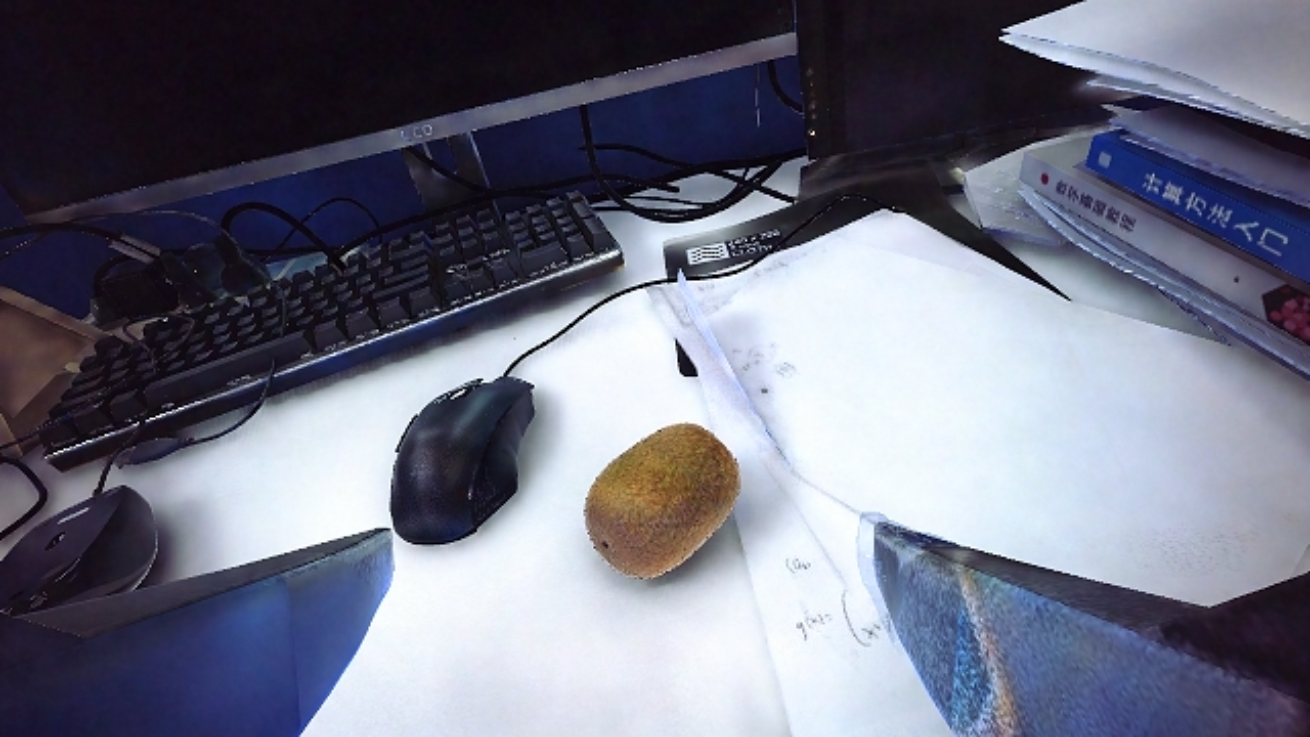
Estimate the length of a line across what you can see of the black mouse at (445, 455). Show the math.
True size ≈ 6.4 cm
Endpoints: (397, 445), (517, 472)
Size in pixels = √((517 - 397)² + (472 - 445)²) = 123 px
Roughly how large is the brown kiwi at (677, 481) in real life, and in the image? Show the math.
True size ≈ 6.8 cm
Endpoints: (601, 557), (719, 440)
Size in pixels = √((719 - 601)² + (557 - 440)²) = 166 px
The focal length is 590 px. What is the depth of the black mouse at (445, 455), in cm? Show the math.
Distance from the camera = focal length · true size / size in pixels = 590 · 6.4 / 123 = 30.7 cm
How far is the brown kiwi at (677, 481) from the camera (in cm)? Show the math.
Distance from the camera = focal length · true size / size in pixels = 590 · 6.8 / 166 = 24.2 cm
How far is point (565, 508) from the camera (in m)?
0.301
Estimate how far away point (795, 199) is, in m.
0.546
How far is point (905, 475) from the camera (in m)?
0.272
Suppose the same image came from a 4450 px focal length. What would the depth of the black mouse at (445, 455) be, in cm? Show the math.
Distance from the camera = focal length · true size / size in pixels = 4450 · 6.4 / 123 = 231.5 cm
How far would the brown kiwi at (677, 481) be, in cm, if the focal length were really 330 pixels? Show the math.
Distance from the camera = focal length · true size / size in pixels = 330 · 6.8 / 166 = 13.5 cm
